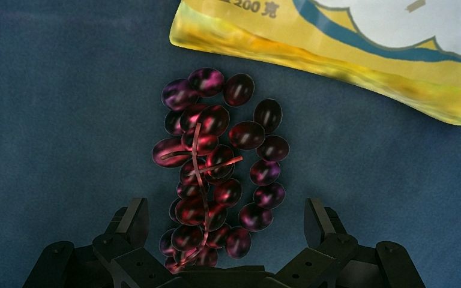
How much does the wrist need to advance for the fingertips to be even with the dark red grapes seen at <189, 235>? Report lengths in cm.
1.1

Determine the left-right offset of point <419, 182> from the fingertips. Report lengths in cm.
12.3 to the right

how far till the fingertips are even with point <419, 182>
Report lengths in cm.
3.2

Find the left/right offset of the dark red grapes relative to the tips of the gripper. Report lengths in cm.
2.3 to the left

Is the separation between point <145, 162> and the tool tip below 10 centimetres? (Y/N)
Y

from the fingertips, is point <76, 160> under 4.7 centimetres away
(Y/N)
N

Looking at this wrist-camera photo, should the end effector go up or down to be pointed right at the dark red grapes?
down

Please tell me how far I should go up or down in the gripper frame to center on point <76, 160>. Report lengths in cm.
1.5 up

